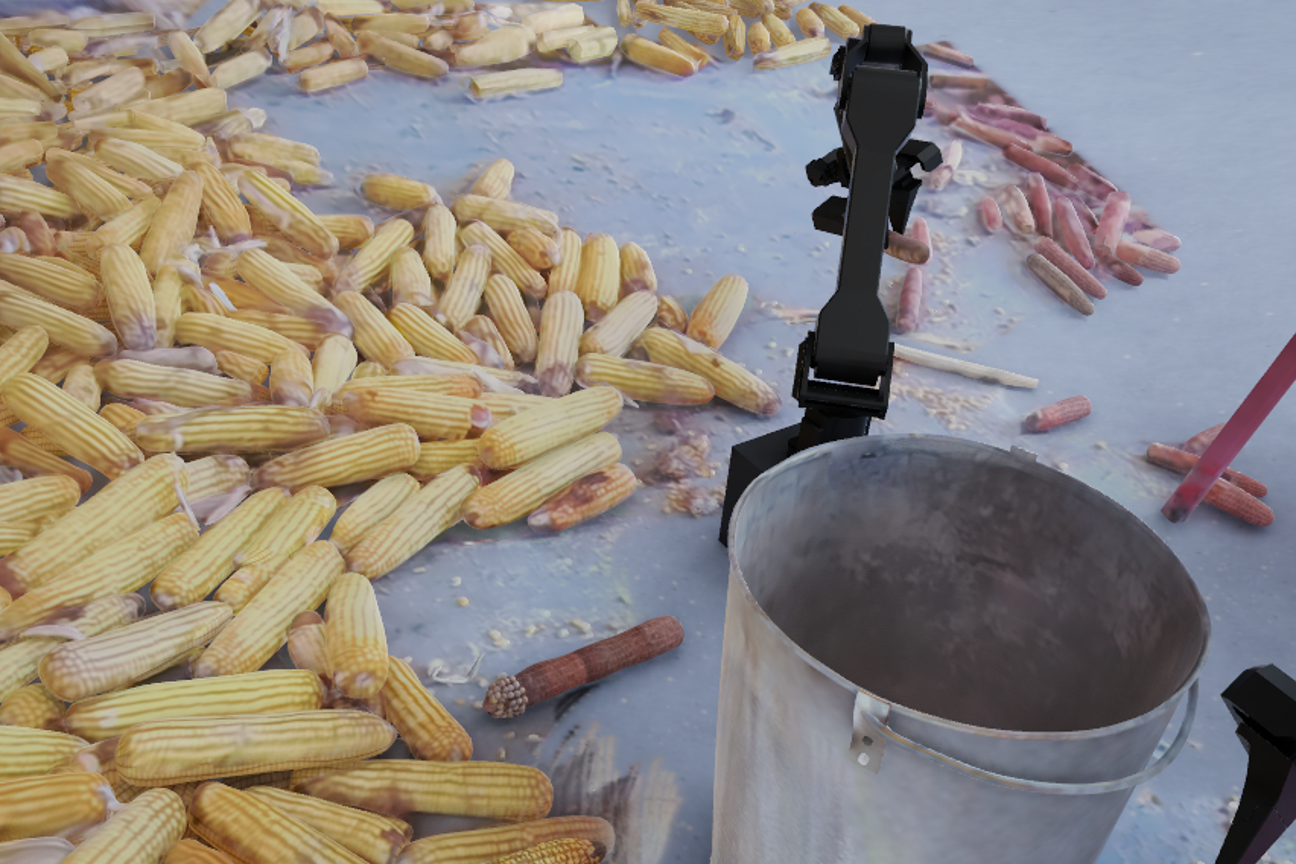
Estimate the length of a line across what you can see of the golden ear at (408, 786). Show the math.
Real span ≈ 21.7 cm
Opposite edges: (289, 781), (553, 794)
Span in pixels = sqrt((553 - 289)^2 + (794 - 781)^2) = 264 px
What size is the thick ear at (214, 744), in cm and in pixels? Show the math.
Real span ≈ 21.7 cm
Opposite edges: (114, 757), (389, 723)
Span in pixels = sqrt((389 - 114)^2 + (757 - 723)^2) = 277 px
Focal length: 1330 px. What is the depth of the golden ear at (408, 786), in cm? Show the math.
Depth = focal length * real span / span in pixels = 1330 * 21.7 / 264 = 109.3 cm
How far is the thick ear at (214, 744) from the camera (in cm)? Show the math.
Depth = focal length * real span / span in pixels = 1330 * 21.7 / 277 = 104.2 cm
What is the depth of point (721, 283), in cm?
183.6
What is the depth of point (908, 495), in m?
1.015
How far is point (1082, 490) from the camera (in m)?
0.951
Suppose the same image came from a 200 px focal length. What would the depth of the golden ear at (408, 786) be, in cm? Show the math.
Depth = focal length * real span / span in pixels = 200 * 21.7 / 264 = 16.4 cm
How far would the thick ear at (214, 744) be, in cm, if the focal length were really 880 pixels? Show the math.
Depth = focal length * real span / span in pixels = 880 * 21.7 / 277 = 68.9 cm
